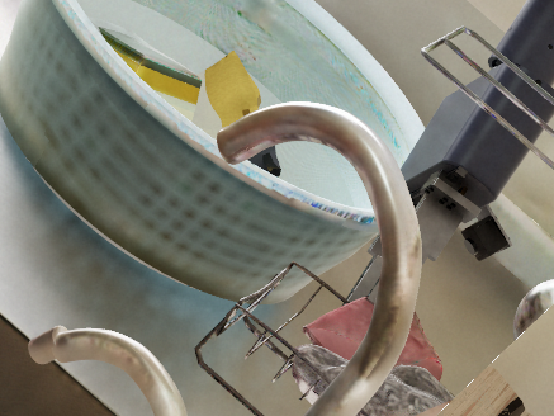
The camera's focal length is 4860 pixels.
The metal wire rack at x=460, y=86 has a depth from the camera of 306 cm.
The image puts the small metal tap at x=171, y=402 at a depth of 266 cm.
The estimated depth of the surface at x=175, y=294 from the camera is 350 cm.
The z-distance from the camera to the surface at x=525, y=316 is 272 cm.
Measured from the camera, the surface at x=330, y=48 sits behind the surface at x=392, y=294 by 83 cm.
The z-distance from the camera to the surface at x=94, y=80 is 343 cm.
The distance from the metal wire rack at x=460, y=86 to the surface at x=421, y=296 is 73 cm.
